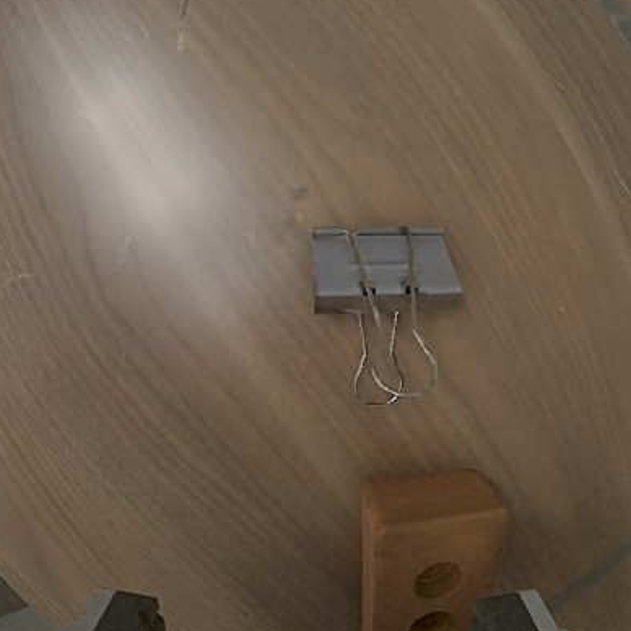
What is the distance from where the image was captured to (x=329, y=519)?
0.185 meters

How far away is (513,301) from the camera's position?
6.91 inches

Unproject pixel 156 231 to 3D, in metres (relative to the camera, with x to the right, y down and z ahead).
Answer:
(-0.064, -0.034, 0.167)

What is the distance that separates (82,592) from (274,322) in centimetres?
19.3

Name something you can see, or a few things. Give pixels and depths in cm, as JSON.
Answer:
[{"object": "binder clip", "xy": [384, 269], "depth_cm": 15.3}, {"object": "brown block", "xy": [436, 586], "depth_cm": 15.7}]

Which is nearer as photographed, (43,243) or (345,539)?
(43,243)

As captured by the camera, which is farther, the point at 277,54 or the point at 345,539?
the point at 345,539

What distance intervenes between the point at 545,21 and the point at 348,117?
117 mm

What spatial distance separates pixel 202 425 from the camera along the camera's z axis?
0.583 feet

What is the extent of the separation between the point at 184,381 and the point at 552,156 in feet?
0.616

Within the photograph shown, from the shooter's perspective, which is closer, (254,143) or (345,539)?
(254,143)

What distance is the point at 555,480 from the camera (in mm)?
188

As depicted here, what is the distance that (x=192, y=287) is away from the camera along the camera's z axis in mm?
170

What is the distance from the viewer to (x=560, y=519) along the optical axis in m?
0.192

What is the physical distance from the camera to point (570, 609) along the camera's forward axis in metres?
0.203

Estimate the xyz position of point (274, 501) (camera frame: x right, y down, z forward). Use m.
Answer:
(-0.019, 0.083, 0.183)

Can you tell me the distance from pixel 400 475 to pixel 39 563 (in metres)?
0.205

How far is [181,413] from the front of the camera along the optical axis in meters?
0.177
